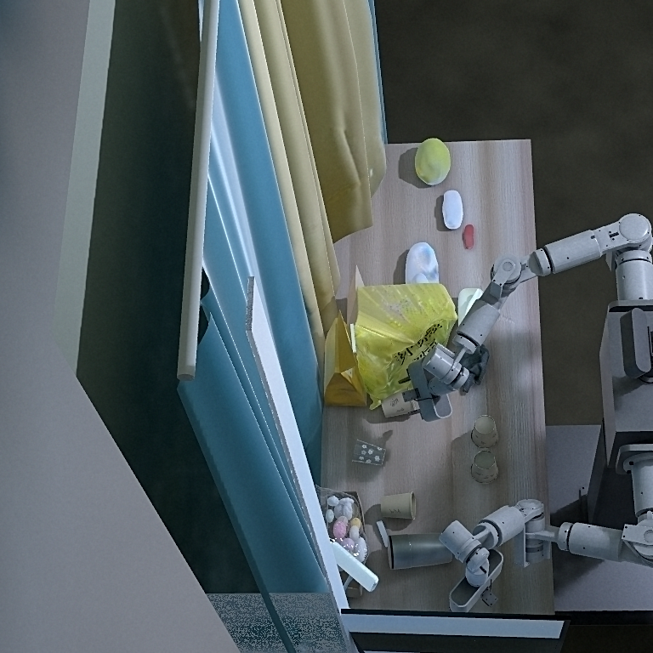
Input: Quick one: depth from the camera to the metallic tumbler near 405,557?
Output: The metallic tumbler near 405,557 sits about 3.67 m away.
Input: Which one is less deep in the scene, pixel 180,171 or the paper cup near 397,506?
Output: Should be pixel 180,171.
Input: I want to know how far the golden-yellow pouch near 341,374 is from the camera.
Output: That's 3.78 m.
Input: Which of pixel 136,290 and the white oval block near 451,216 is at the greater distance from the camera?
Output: Farther: the white oval block near 451,216
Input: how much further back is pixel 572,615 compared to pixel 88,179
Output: Around 2.20 m, I think.
